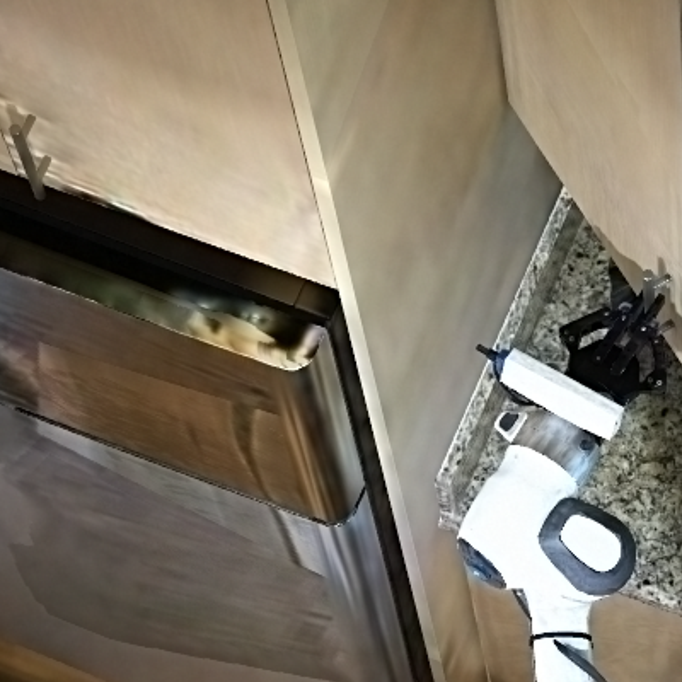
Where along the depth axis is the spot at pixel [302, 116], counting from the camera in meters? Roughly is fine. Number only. 4.0
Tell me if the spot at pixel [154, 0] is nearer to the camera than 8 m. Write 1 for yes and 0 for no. 1
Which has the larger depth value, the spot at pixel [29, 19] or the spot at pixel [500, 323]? spot at pixel [500, 323]
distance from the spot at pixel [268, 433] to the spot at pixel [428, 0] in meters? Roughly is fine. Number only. 0.6
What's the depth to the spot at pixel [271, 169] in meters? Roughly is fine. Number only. 4.2
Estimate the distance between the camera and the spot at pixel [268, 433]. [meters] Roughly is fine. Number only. 4.7
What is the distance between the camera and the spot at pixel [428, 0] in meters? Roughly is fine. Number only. 4.3
